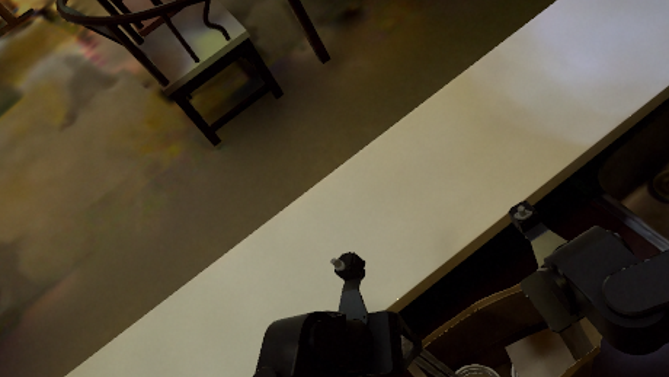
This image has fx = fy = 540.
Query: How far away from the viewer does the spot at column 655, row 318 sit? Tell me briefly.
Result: Depth: 16.9 inches.
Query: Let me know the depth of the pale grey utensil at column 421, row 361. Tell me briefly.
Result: Somewhere near 27.0 inches.
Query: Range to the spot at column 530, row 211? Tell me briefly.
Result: 23.8 inches, roughly.
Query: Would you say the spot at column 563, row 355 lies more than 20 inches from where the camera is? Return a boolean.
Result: True
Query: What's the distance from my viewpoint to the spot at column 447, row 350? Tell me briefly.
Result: Maybe 30.3 inches.
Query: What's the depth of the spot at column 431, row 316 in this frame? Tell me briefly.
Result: Approximately 39.5 inches.
